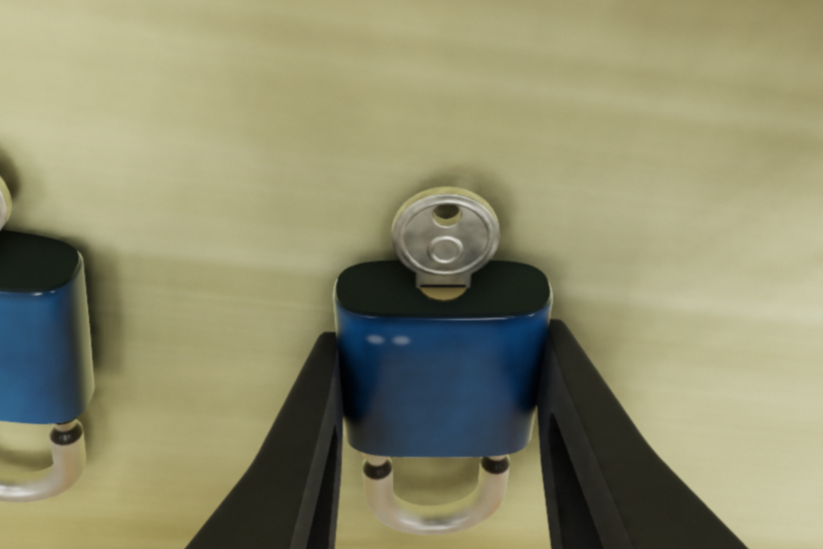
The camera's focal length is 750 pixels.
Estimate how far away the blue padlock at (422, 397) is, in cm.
12.6
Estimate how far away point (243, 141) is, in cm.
11.1
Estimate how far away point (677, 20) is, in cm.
10.0
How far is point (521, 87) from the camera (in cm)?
10.6
